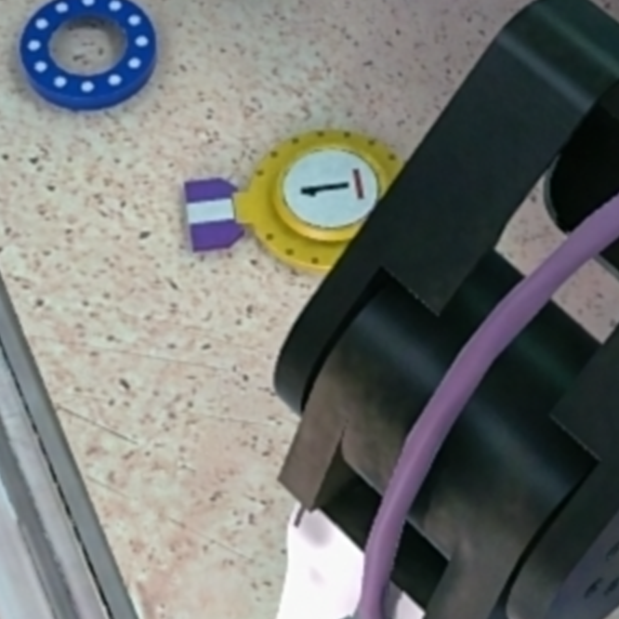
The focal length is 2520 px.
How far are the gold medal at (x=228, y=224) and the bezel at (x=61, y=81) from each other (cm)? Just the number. 10.4
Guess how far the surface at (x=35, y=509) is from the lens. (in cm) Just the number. 101.9
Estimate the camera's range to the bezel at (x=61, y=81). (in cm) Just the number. 110.6
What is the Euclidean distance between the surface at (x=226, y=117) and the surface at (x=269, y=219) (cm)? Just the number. 6.1
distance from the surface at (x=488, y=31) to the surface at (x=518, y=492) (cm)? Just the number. 59.1
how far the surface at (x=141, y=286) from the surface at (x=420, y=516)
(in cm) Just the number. 48.9
